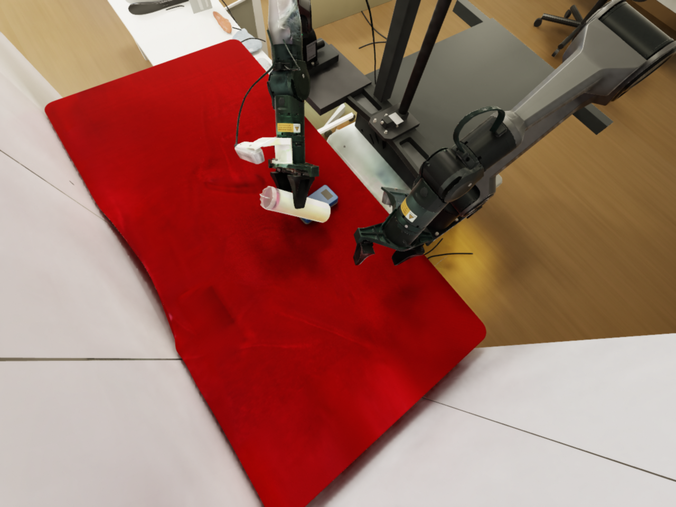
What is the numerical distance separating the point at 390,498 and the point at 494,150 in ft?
1.790

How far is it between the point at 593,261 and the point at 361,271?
5.640 feet

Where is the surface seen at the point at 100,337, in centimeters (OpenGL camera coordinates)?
(-34.3, -12.2, -41.2)

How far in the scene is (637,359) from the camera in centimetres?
36.1

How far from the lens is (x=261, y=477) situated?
551mm

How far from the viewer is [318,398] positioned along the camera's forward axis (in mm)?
608

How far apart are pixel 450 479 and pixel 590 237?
1.947 meters

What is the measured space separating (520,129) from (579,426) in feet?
1.199

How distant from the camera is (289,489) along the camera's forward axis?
0.548 metres

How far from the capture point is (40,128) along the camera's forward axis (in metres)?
0.705

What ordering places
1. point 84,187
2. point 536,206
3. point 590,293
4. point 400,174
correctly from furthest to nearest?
1. point 536,206
2. point 590,293
3. point 400,174
4. point 84,187

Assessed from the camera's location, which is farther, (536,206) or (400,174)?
(536,206)

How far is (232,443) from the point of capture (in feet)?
1.856

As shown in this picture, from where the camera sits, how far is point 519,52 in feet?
3.394

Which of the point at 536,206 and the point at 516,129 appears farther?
the point at 536,206

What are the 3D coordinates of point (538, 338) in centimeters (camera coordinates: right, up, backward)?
(103.7, -44.0, -147.4)

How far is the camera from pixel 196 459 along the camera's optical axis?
1.459ft
